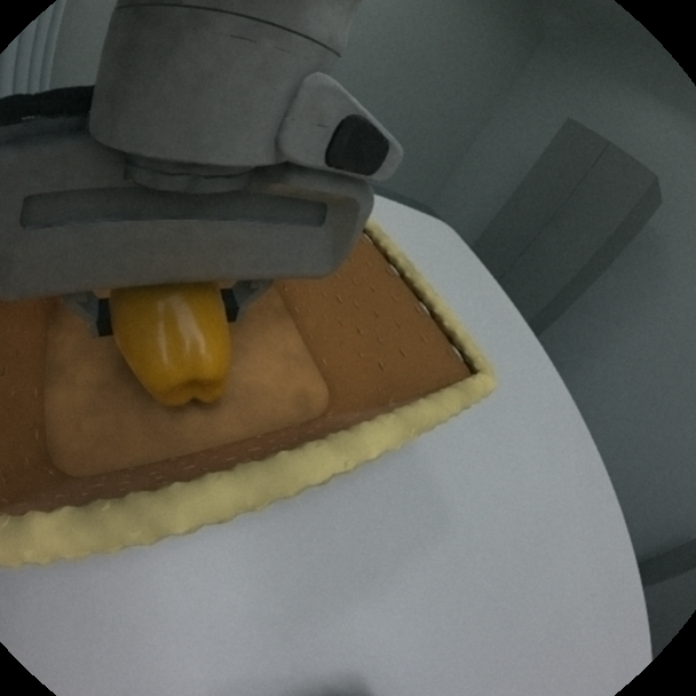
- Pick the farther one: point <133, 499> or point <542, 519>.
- It's point <542, 519>.
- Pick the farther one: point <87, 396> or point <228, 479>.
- It's point <87, 396>.
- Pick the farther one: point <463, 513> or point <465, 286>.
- It's point <465, 286>.
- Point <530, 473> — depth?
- Roughly 288 millimeters from the viewpoint.
